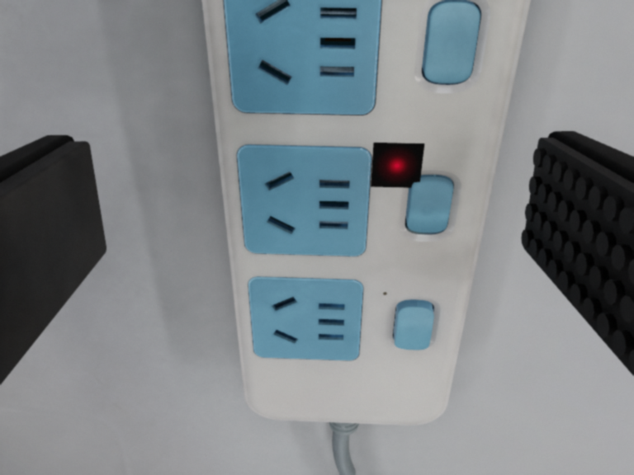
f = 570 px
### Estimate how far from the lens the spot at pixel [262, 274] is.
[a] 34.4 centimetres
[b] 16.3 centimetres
[b] 16.3 centimetres

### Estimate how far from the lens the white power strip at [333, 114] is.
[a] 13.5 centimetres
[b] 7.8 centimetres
[a] 13.5 centimetres

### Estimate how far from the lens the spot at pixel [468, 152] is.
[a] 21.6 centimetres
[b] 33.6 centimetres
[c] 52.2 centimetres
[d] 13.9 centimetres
[d] 13.9 centimetres

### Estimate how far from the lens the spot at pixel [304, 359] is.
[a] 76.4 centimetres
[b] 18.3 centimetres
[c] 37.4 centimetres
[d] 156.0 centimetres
[b] 18.3 centimetres

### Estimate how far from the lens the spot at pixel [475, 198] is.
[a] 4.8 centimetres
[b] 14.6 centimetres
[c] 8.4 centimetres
[b] 14.6 centimetres

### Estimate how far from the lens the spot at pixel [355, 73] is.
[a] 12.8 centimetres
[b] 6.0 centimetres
[a] 12.8 centimetres

